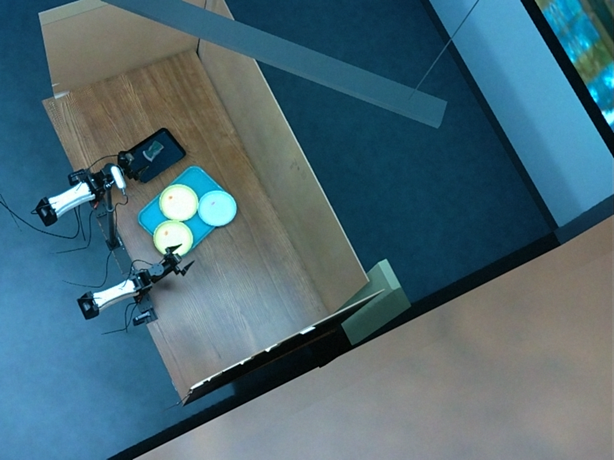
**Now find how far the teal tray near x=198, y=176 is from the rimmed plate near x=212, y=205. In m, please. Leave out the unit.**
0.17

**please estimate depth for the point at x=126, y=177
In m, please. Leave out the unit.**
4.28

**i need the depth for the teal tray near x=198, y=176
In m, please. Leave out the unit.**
4.34

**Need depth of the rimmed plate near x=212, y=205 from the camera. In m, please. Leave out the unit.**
4.30

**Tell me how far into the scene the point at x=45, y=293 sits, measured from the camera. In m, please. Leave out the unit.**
4.76

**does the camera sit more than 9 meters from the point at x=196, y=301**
No

